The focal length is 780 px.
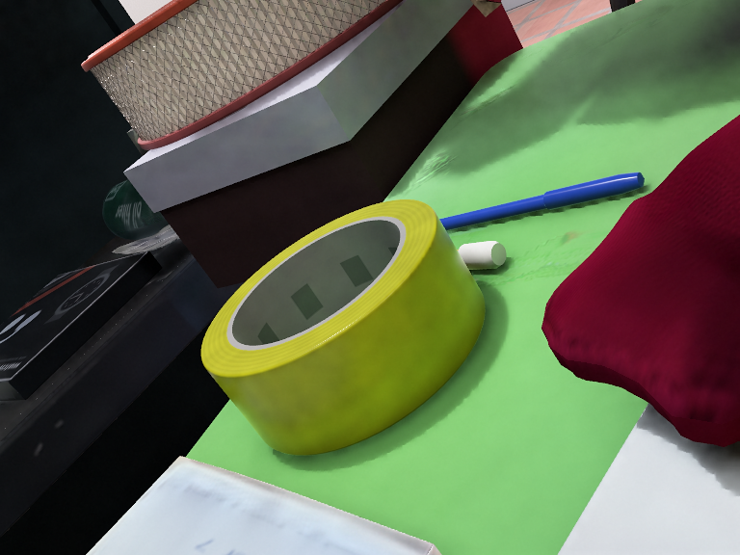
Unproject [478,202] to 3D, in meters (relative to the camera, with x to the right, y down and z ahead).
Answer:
(0.055, -0.038, 0.400)

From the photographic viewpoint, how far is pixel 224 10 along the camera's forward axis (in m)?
0.505

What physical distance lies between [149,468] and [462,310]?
102.3cm

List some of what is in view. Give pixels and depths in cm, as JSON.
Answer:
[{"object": "blue pen", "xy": [570, 195], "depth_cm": 33.8}, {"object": "pencil", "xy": [474, 253], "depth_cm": 33.3}, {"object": "black watch box", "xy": [82, 310], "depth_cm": 82.2}, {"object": "yellow tape roll", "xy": [294, 365], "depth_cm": 26.7}]

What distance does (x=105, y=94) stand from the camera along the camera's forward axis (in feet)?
3.949

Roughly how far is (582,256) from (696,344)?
169 millimetres

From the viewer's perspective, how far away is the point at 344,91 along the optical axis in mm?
473

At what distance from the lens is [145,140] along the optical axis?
2.016 ft

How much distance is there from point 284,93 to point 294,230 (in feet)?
0.330

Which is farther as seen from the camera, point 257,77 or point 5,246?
point 5,246

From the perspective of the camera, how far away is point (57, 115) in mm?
1148

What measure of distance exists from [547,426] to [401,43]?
35.3cm

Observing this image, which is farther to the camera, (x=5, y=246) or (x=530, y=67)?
(x=5, y=246)

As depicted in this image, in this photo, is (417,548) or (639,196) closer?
(417,548)

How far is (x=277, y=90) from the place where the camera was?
0.518 metres

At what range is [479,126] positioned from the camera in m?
0.495

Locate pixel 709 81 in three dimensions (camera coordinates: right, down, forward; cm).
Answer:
(16.2, -9.3, 37.3)

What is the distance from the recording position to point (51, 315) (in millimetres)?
876
